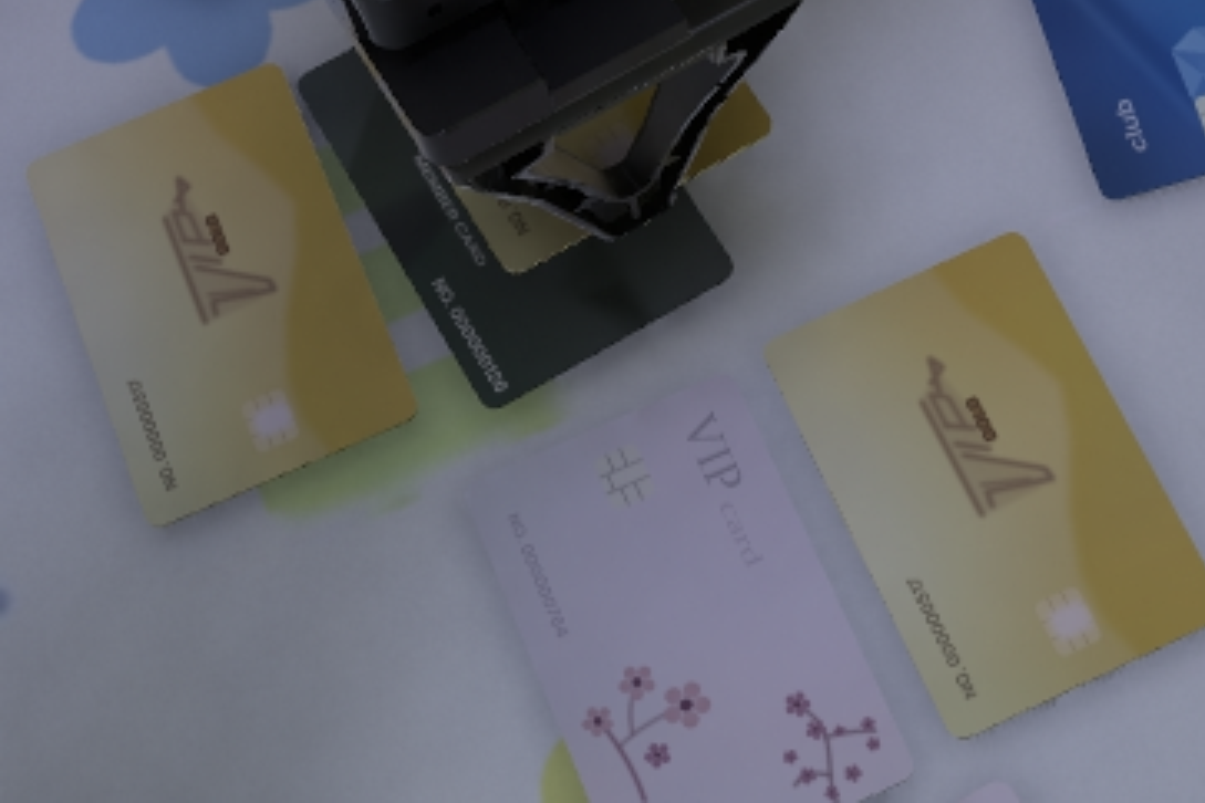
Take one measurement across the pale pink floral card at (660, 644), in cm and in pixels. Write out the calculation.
True size: about 5.5 cm
Edges: (544, 695), (825, 572)
Size in the image = sqrt((825 - 544)^2 + (695 - 572)^2) = 307 px
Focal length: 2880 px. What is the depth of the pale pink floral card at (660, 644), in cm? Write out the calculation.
Depth = focal length * true size / size in the image = 2880 * 5.5 / 307 = 51.6 cm
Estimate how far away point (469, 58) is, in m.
0.425
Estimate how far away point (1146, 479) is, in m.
0.520
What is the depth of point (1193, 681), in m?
0.506
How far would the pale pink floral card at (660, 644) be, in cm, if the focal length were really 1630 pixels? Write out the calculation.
Depth = focal length * true size / size in the image = 1630 * 5.5 / 307 = 29.2 cm
